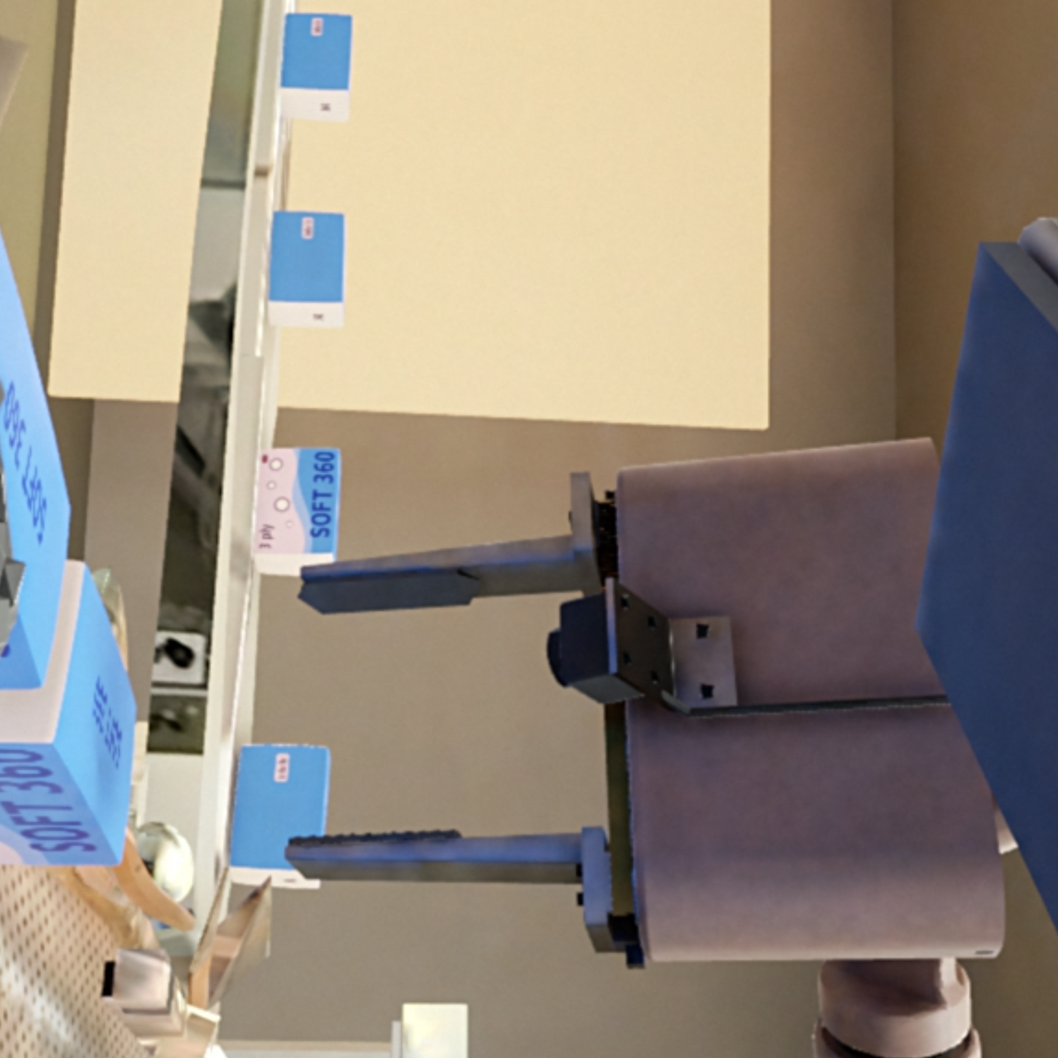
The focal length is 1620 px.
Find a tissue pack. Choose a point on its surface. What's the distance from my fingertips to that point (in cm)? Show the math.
Where the fingertips would meet: at (474, 431), depth: about 9.2 cm
Tissue pack: at (316, 294), depth: about 190.5 cm
Forward = object depth - fingertip depth = 190.5 - 9.2 = 181.3 cm
Right of the fingertips: about -19.1 cm
Down from the fingertips: about -19.8 cm
Distance = sqrt(forward^2 + right^2 + down^2) = sqrt(181.3^2 + (-19.1)^2 + (-19.8)^2) = 183.4 cm
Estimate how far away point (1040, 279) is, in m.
0.08
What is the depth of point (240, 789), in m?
1.63
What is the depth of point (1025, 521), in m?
0.08
